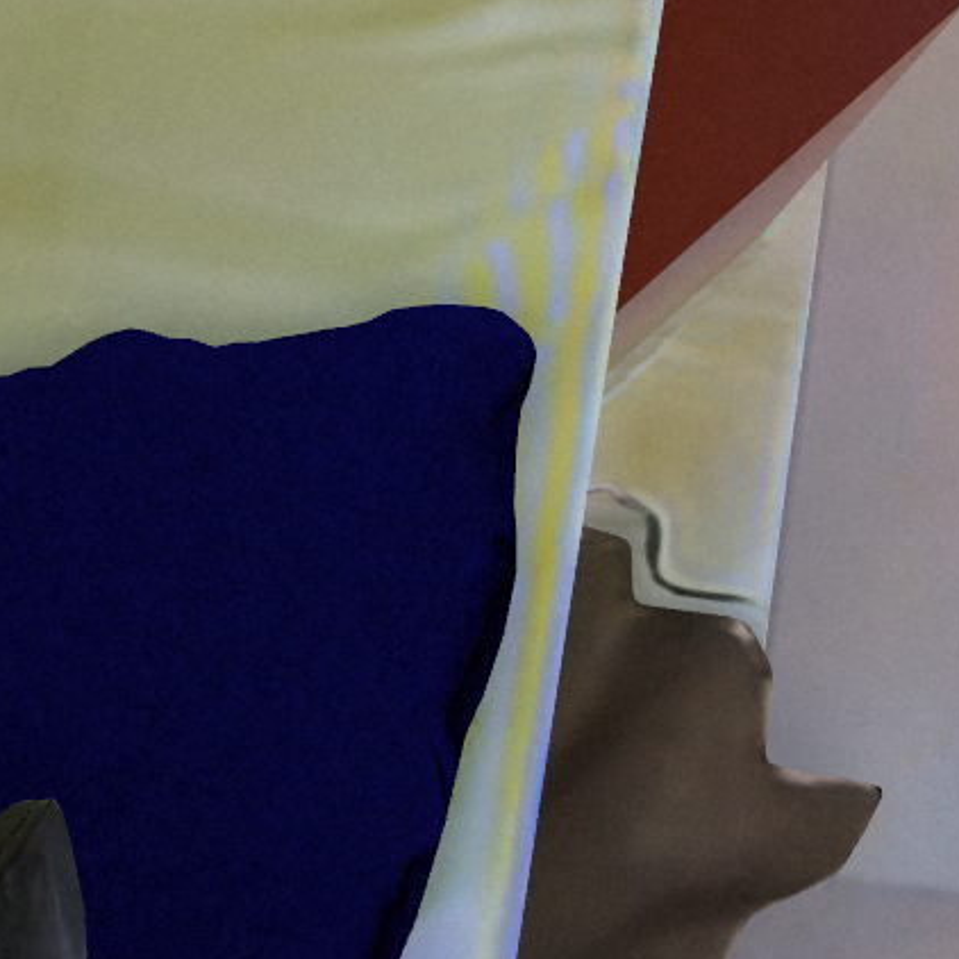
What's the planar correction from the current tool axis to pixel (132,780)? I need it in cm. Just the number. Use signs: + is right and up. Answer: (-5.4, -6.0)
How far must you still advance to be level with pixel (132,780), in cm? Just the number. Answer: 7.8
